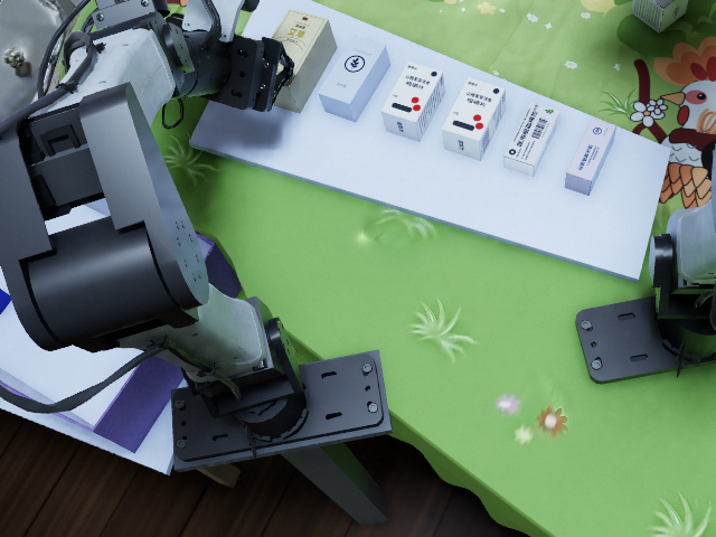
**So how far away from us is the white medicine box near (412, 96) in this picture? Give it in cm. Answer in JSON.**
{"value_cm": 89.3}

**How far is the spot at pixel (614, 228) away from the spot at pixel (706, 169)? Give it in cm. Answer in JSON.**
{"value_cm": 11.5}

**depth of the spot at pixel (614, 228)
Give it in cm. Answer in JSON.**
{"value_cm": 83.3}

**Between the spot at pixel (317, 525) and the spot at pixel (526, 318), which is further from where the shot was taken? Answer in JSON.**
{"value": "spot at pixel (317, 525)"}

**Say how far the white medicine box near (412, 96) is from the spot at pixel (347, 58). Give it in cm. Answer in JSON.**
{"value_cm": 9.2}

